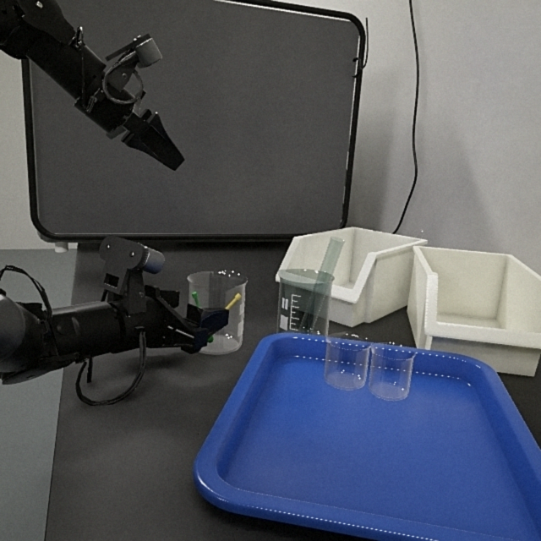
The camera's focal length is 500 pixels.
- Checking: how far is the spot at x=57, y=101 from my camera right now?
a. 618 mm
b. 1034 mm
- b. 1034 mm
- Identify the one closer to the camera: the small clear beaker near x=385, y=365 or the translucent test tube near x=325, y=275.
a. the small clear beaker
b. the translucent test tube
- a. the small clear beaker
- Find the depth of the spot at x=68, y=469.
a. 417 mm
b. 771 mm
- a. 417 mm
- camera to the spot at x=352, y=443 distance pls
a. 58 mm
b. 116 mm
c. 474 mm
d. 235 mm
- c. 474 mm
